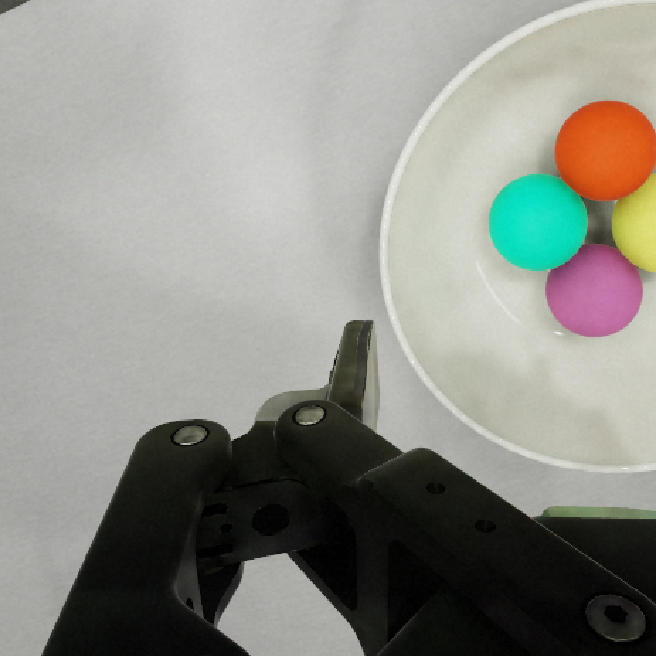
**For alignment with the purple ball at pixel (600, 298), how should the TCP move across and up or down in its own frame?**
Right: 35 mm, down: 39 mm

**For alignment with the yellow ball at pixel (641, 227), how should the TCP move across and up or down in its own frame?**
Right: 48 mm, down: 11 mm

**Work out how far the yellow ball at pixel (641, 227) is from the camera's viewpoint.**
Roughly 283 mm

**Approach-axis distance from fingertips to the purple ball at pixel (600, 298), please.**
Roughly 112 mm

